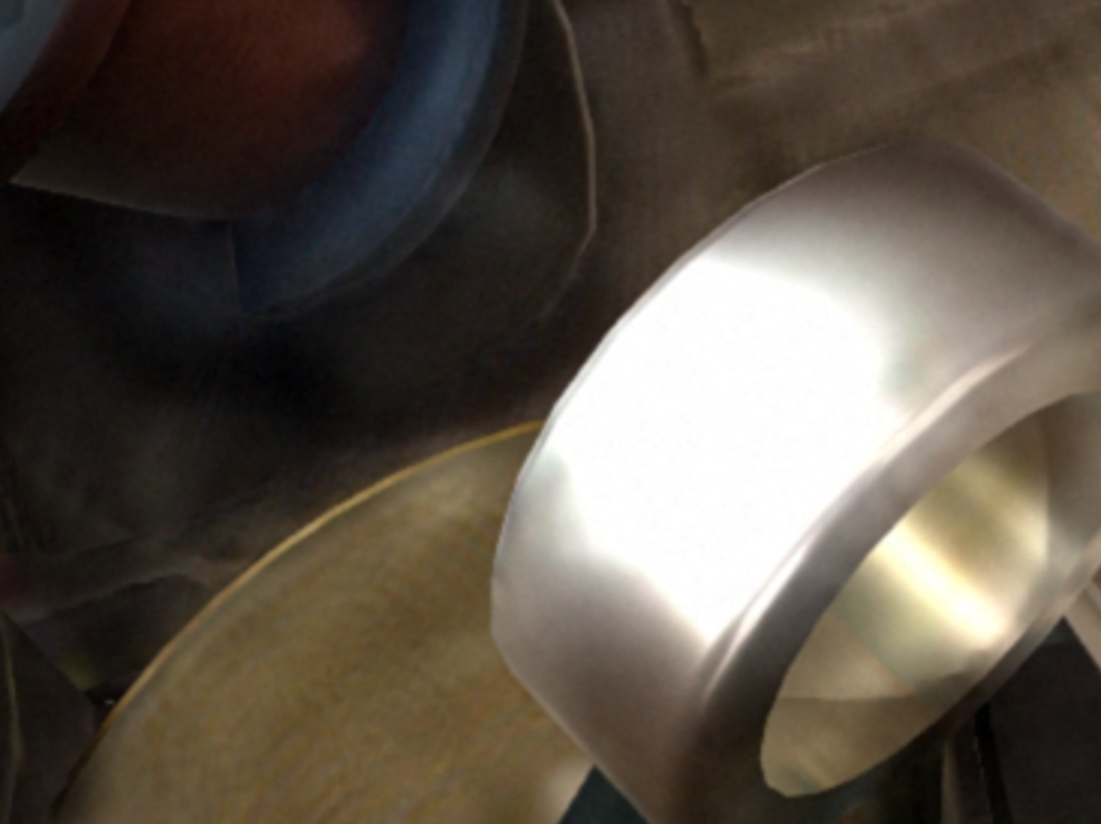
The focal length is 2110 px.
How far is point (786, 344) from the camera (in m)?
0.06
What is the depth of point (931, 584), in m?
0.08
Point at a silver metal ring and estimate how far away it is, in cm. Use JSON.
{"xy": [771, 455], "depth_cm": 5.9}
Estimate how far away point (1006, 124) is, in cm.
52.5
